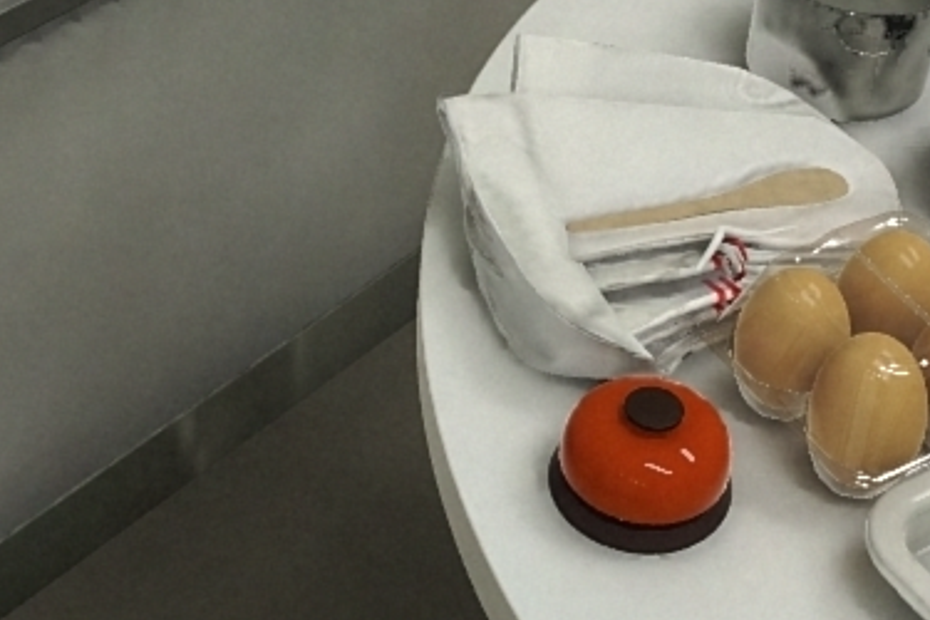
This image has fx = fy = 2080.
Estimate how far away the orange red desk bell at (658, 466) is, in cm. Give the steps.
Real size: about 7.2 cm
Opposite edges: (548, 466), (730, 466)
Size in pixels = 730 - 548 = 182 px
Distance from the camera = focal length * real size / size in pixels = 2080 * 7.2 / 182 = 82.3 cm
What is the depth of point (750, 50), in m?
1.019
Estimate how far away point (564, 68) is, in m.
0.937
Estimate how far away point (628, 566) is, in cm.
78.0
